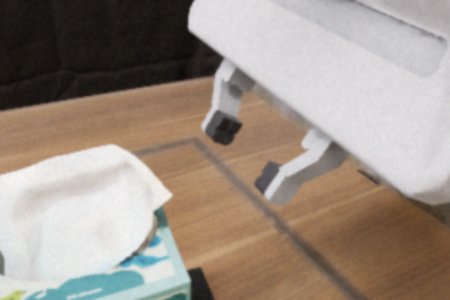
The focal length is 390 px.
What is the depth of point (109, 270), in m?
0.22
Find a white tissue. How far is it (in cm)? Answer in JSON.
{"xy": [113, 218], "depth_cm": 22.4}
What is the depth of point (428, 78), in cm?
14.7
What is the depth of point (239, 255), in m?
0.51
